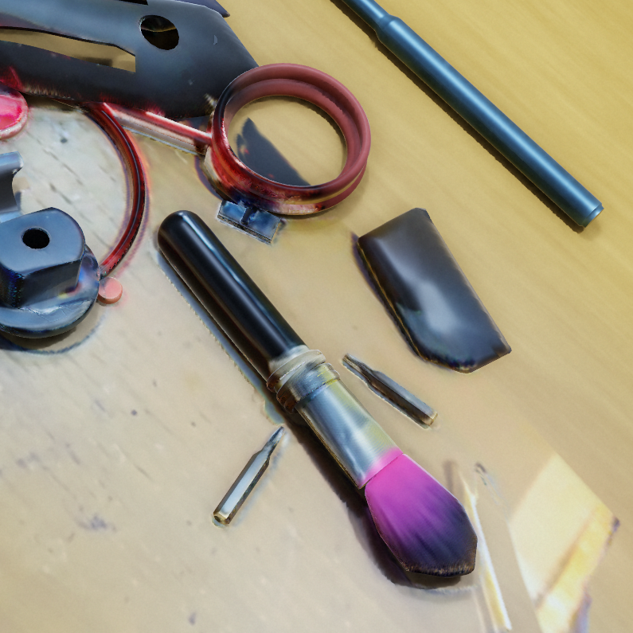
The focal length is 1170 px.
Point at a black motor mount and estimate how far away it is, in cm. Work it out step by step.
Location: (22, 279)
Edge pixels: (5, 331), (72, 217)
Apparent size = √((72 − 5)² + (331 − 217)²) = 132 px
Real size ≈ 3.1 cm
Distance = focal length × real size ÷ apparent size = 1170 × 3.1 ÷ 132 = 27.5 cm
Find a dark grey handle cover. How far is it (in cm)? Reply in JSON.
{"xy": [182, 80], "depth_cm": 32.0}
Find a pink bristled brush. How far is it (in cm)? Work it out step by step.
Location: (197, 255)
Edge pixels: (182, 210), (463, 575)
Apparent size = √((463 − 182)² + (575 − 210)²) = 461 px
Real size ≈ 11.2 cm
Distance = focal length × real size ÷ apparent size = 1170 × 11.2 ÷ 461 = 28.4 cm
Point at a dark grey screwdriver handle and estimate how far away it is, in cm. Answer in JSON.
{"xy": [553, 177], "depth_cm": 33.9}
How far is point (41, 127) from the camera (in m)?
0.315
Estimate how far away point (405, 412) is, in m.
0.300
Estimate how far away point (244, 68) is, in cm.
33.2
